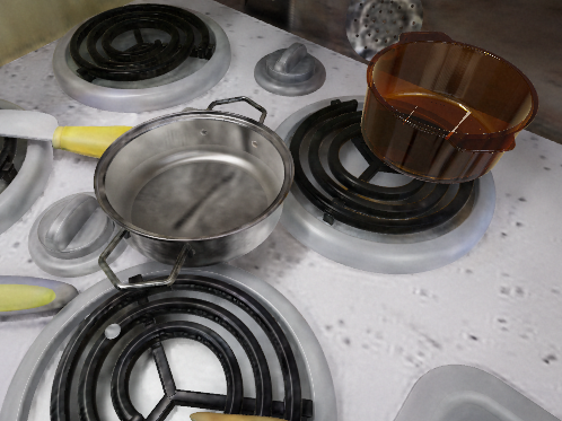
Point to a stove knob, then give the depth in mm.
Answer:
(64,235), 209 mm

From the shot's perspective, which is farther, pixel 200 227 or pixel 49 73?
pixel 49 73

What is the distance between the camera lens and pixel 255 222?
7.43 inches

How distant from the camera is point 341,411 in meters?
0.18

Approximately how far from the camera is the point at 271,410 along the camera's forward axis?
0.548 feet

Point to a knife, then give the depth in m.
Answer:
[9, 126], 0.248 m

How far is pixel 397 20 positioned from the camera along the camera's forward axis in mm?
290

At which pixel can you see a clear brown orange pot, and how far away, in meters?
[435, 99], 0.284 meters

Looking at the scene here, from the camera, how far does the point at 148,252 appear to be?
0.20 m

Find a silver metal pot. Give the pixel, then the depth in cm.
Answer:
(201, 181), 24.7 cm

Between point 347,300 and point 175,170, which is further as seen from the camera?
point 175,170

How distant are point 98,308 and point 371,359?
122 millimetres

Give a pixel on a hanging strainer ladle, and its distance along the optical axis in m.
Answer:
(357, 25), 0.303 m

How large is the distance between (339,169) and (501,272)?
97 millimetres

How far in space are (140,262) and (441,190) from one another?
163mm

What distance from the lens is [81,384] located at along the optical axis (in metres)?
0.17

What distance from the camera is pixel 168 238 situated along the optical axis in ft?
0.59

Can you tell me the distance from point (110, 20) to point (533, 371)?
35.4 centimetres

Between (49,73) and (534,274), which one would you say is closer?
(534,274)

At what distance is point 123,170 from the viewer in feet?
0.76

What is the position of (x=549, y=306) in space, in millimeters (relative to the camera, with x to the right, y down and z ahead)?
(129, 46, 221)

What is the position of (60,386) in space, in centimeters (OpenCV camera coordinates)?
(-8.5, 6.8, 16.5)
